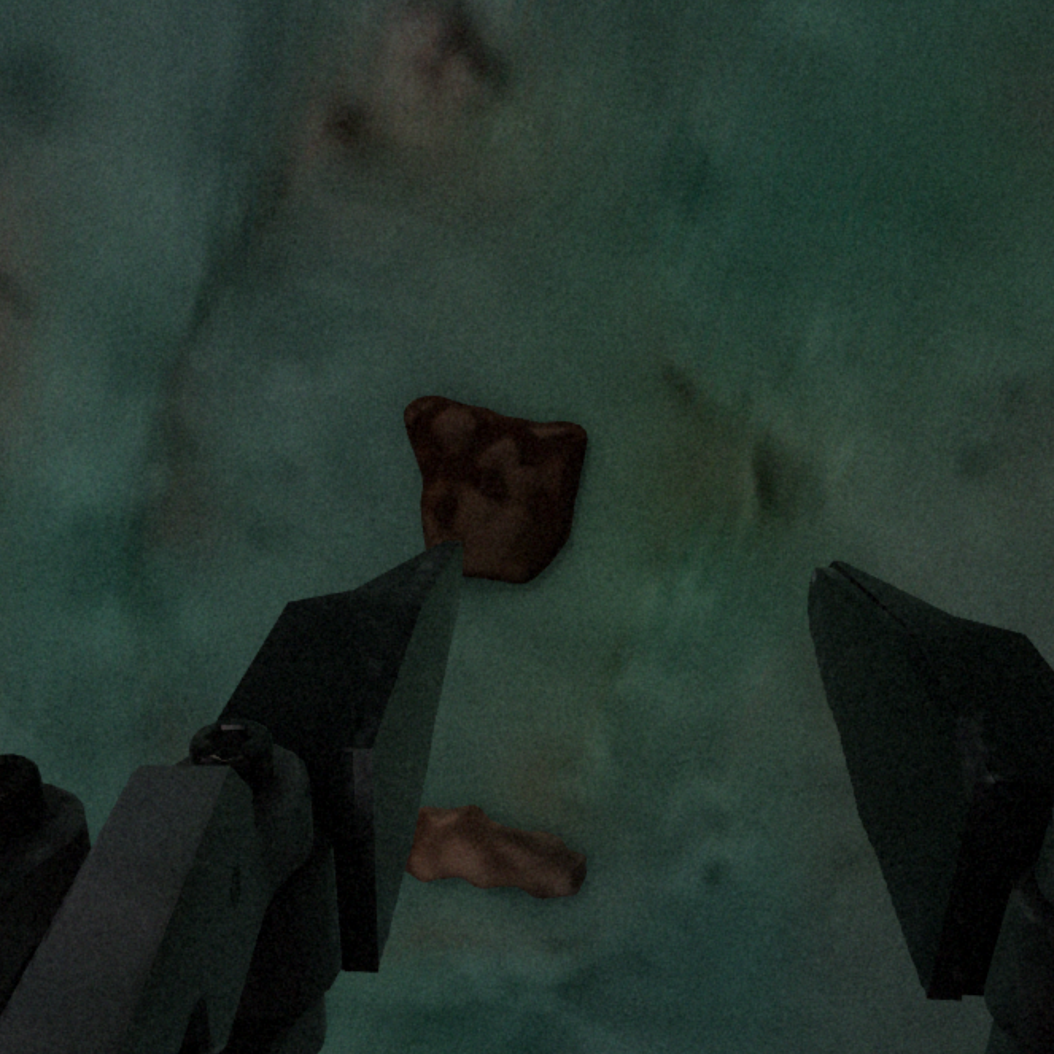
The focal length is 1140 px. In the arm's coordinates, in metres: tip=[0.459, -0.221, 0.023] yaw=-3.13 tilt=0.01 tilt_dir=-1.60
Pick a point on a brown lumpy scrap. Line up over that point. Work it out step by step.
Brown lumpy scrap: at (463, 857)
Spot straight below the gripper: (628, 485)
Error right in the image ≈ -0.025 m
Error up in the image ≈ -0.068 m
Image right, in the arm's axes = (cos(yaw), sin(yaw)) = (cos(-3.13), sin(-3.13)) = (-1.000, -0.012)
Image up, in the arm's axes = (-sin(yaw), cos(yaw)) = (0.012, -1.000)
Move = error right * image right + error up * image up = -0.025 * (-1.000, -0.012) + (-0.068) * (0.012, -1.000) = (0.024, 0.068) m
Goal = tip + move = (0.459, -0.221) + (0.024, 0.068) = (0.483, -0.153) m
Distance to move = sqrt(0.024^2 + 0.068^2) = 0.072 m
Already lined up (within 0.02 m)? 0.072 >= 0.02, so no
